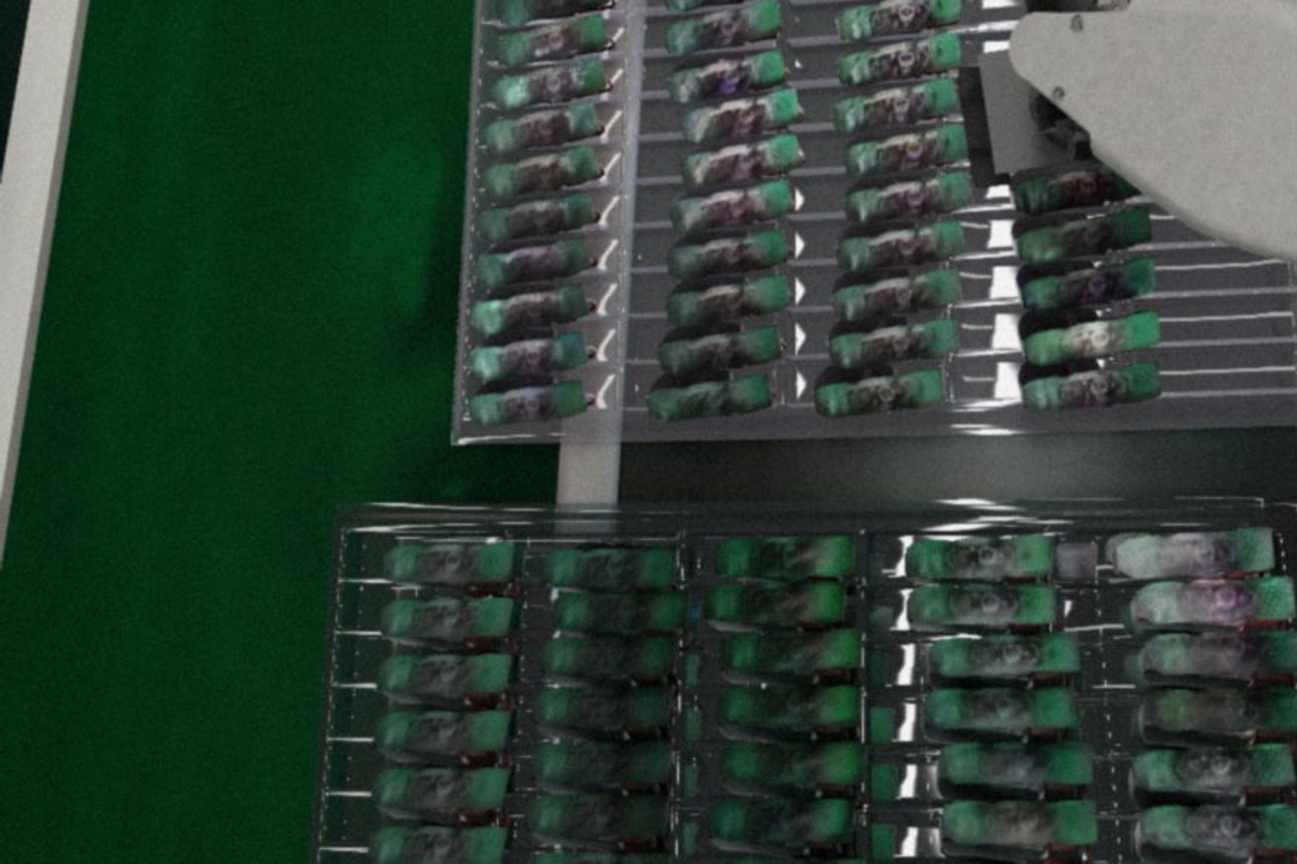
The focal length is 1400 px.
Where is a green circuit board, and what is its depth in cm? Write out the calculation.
Pixel: (762, 247)
Opposite edges: (665, 259), (786, 243)
Size in the image = sqrt((786 - 665)**2 + (259 - 243)**2) = 122 px
Physical size ~ 7.6 cm
Distance from the camera = focal length * physical size / size in the image = 1400 * 7.6 / 122 = 87.2 cm
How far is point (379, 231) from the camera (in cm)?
95.4
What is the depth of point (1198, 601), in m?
0.703
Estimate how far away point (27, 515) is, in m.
0.958
